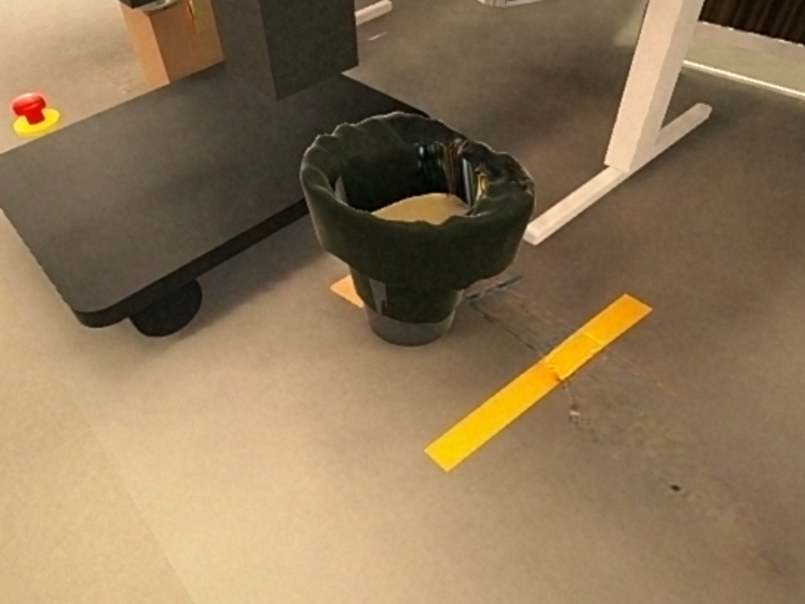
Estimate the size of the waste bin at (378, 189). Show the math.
Physical size ~ 24.9 cm
Edges: (340, 259), (513, 157)
Apparent size = sqrt((513 - 340)**2 + (259 - 157)**2) = 201 px
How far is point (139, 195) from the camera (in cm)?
100.4
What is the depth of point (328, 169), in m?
0.772
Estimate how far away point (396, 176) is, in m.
0.812
